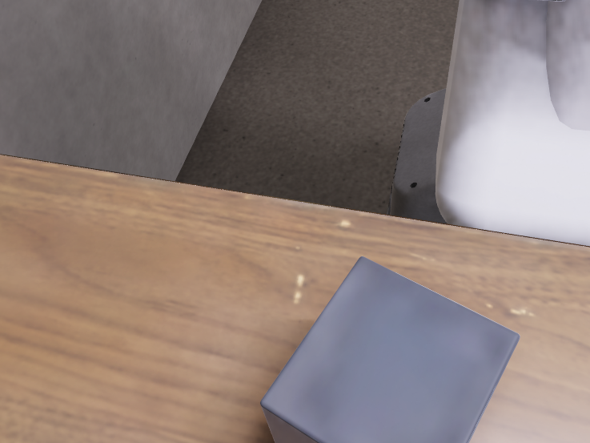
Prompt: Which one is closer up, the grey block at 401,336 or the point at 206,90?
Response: The grey block at 401,336

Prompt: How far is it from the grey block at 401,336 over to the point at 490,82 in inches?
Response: Roughly 14.1 inches

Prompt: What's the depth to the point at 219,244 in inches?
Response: Roughly 10.1 inches

